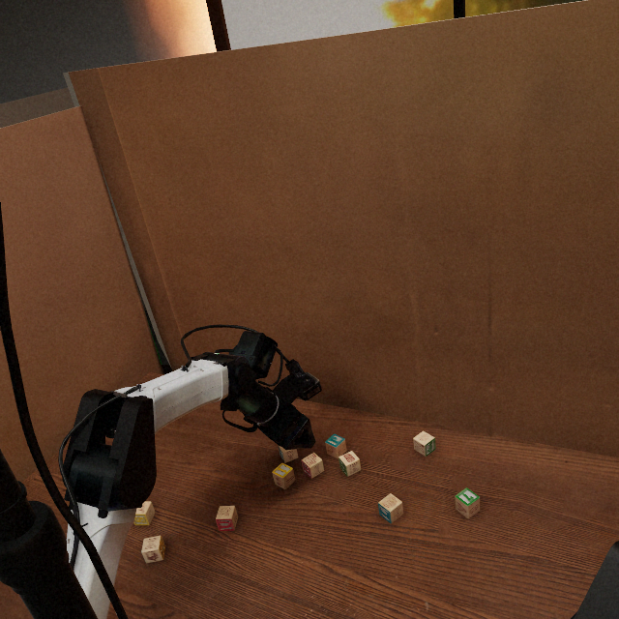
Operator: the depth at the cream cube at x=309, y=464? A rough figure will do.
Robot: 109 cm
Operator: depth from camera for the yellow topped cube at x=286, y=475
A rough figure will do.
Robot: 107 cm
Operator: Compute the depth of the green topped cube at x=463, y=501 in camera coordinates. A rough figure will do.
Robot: 96 cm
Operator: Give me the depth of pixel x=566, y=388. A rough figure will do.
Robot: 101 cm
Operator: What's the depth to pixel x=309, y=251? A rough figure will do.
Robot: 113 cm
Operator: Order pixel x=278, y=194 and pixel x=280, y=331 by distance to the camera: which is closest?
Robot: pixel x=278, y=194
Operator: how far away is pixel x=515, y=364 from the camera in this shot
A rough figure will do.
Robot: 103 cm
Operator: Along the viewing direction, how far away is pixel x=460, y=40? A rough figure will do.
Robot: 82 cm
